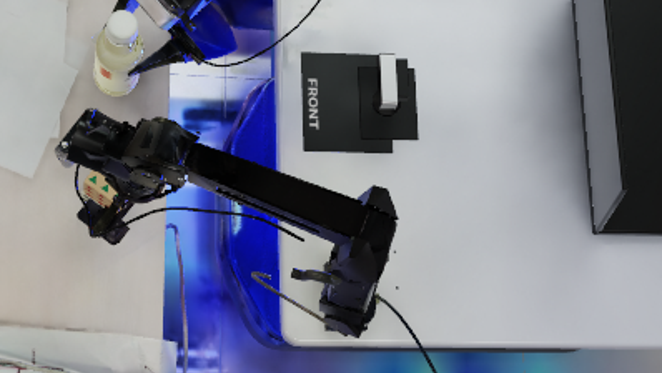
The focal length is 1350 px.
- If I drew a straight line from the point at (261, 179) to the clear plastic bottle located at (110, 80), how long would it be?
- about 1.6 ft
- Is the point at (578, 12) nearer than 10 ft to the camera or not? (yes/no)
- yes
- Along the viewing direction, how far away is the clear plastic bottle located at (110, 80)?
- about 6.0 ft
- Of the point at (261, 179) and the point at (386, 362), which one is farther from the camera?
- the point at (386, 362)
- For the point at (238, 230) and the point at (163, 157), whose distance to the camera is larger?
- the point at (238, 230)
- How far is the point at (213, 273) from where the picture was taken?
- about 8.6 ft
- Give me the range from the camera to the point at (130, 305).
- about 6.0 ft
